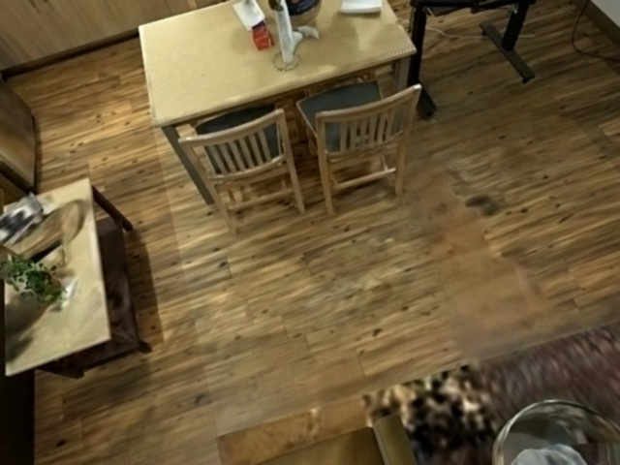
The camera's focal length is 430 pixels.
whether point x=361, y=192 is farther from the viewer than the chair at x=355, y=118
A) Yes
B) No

A

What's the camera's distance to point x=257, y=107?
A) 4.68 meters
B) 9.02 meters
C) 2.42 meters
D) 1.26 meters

C

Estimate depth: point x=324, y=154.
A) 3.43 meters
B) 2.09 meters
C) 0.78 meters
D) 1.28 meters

B

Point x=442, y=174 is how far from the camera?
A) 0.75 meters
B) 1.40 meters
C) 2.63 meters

C

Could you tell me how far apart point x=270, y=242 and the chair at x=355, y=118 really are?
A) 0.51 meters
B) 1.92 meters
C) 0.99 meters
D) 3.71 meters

C

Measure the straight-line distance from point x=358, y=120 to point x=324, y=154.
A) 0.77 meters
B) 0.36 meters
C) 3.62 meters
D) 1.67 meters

B

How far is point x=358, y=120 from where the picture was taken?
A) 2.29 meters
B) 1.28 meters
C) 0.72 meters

A

